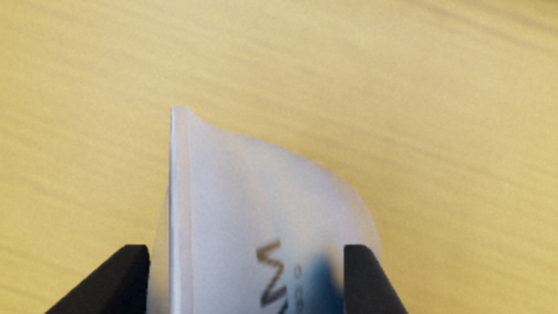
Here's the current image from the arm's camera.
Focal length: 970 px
Q: What's the distance from my viewpoint to the surface at [159, 296] in inches? Reply in plain English.
A: In camera coordinates, the surface at [159, 296] has a depth of 3.6 inches.
Q: What's the distance from my viewpoint to the surface at [172, 284] in inches? Reply in plain English.
A: In camera coordinates, the surface at [172, 284] has a depth of 2.9 inches.
Q: What's the distance from my viewpoint to the surface at [236, 168] in inches? Reply in plain English.
A: In camera coordinates, the surface at [236, 168] has a depth of 3.5 inches.
Q: What's the distance from my viewpoint to the surface at [122, 273] in inches? Reply in plain English.
A: In camera coordinates, the surface at [122, 273] has a depth of 4.4 inches.
Q: What's the distance from my viewpoint to the surface at [261, 190] in inches? Reply in plain English.
A: In camera coordinates, the surface at [261, 190] has a depth of 3.8 inches.
Q: What's the distance from my viewpoint to the surface at [181, 246] in inches? Reply in plain English.
A: In camera coordinates, the surface at [181, 246] has a depth of 2.9 inches.
